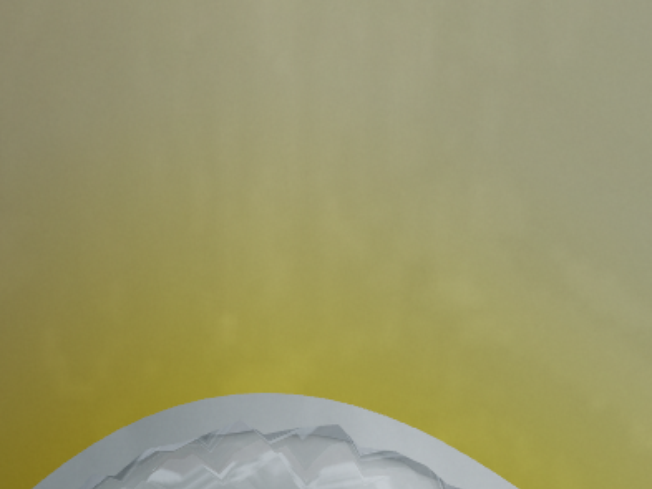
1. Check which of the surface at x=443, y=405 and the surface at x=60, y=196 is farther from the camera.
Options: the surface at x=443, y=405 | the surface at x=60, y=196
the surface at x=443, y=405
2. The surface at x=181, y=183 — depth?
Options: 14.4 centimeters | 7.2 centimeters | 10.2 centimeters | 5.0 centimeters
10.2 centimeters
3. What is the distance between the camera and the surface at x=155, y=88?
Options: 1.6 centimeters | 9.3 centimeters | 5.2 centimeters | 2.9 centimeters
9.3 centimeters
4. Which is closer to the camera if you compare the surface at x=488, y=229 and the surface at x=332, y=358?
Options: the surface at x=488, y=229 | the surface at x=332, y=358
the surface at x=488, y=229
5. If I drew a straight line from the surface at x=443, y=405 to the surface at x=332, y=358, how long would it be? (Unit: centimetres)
0.7 centimeters
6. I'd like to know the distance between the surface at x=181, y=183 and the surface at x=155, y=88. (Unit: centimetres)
1.0 centimeters
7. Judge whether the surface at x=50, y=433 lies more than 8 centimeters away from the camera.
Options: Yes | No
Yes
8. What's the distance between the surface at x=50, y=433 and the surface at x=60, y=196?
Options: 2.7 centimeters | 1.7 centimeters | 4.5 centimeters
2.7 centimeters
